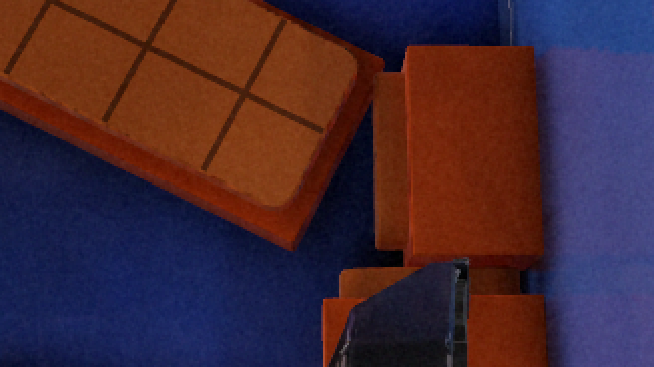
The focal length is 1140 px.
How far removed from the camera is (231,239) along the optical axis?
18.0 cm

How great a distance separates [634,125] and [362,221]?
0.059 m

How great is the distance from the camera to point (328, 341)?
0.160 metres

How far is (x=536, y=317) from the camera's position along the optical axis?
0.530 ft

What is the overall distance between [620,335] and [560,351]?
0.081 ft

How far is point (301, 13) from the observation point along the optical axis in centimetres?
18.8

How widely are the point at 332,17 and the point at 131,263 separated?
0.051 meters

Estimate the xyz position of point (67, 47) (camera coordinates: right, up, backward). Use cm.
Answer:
(-3.8, 2.0, -17.1)

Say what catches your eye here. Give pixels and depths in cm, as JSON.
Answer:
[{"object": "long orange brick", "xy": [103, 67], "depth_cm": 17.1}, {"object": "small orange brick", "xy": [430, 171], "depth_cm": 16.6}]

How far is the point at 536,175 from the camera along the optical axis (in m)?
0.166

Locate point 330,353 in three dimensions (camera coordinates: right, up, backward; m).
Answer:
(0.000, -0.024, -0.160)

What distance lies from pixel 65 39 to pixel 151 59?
13 mm

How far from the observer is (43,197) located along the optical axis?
181 millimetres

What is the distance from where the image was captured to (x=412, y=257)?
0.166 m

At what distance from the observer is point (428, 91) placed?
0.169 metres
